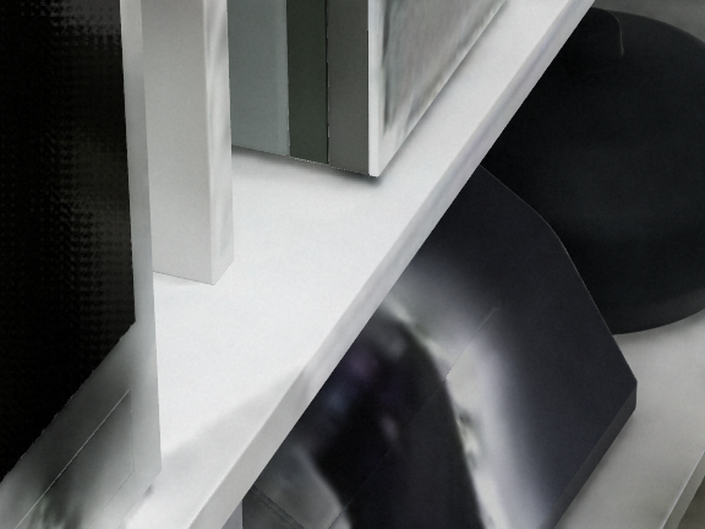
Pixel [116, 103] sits 1077 millimeters from the camera.
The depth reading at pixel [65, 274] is 1069 millimeters.
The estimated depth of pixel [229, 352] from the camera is 1241 millimeters.
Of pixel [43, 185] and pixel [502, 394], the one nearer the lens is pixel [43, 185].
